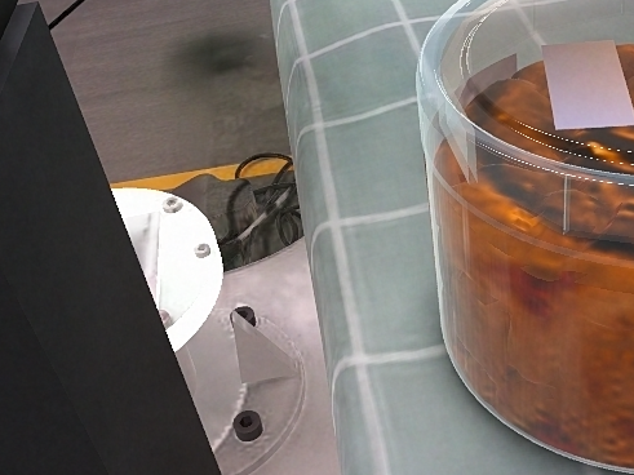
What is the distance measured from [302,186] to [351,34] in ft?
0.245

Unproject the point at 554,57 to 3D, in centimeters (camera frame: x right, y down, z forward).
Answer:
(4.0, -3.0, 14.5)

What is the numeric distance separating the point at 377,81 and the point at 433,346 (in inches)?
4.38

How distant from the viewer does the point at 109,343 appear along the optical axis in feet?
1.299

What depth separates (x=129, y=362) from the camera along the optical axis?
0.424 meters

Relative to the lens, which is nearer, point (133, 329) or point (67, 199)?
point (67, 199)

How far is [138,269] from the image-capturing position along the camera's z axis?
0.472 metres

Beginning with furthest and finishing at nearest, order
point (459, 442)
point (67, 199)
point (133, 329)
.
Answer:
point (133, 329), point (67, 199), point (459, 442)

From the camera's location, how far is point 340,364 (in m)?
0.193

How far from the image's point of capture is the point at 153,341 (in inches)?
18.74

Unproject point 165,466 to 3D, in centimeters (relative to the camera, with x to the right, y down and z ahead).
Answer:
(-7.9, 12.0, 45.8)

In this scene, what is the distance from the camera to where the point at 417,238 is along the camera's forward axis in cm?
21.7

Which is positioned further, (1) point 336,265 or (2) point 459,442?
(1) point 336,265

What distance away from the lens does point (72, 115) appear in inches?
15.77

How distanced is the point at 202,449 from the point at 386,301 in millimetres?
379

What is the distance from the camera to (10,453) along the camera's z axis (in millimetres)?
352

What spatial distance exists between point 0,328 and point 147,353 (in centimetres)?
15.7

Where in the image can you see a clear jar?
(524, 342)
